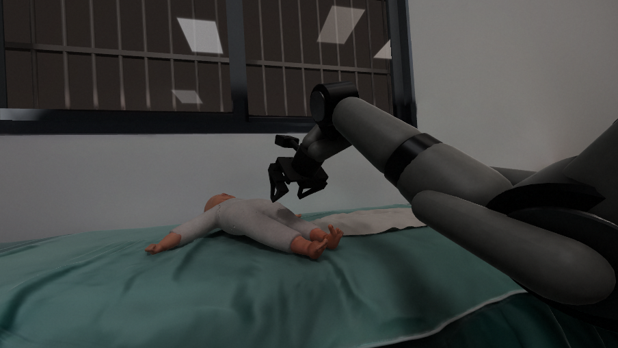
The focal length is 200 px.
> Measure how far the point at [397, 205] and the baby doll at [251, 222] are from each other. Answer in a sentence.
The baby doll at [251, 222] lies at a distance from the point at [397, 205] of about 732 millimeters.
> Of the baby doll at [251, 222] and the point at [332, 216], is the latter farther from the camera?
Yes
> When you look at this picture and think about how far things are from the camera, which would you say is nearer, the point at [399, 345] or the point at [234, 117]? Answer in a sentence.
Out of the point at [399, 345] and the point at [234, 117], closest to the camera is the point at [399, 345].
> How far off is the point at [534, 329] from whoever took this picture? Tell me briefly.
The point at [534, 329] sits 338 millimeters from the camera.
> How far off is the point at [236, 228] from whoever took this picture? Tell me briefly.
The point at [236, 228] is at a depth of 435 millimeters.
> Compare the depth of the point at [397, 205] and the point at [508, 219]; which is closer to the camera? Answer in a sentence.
Of the point at [397, 205] and the point at [508, 219], the shallower in depth is the point at [508, 219].
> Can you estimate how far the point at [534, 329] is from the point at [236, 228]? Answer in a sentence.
The point at [236, 228] and the point at [534, 329] are 541 millimeters apart.
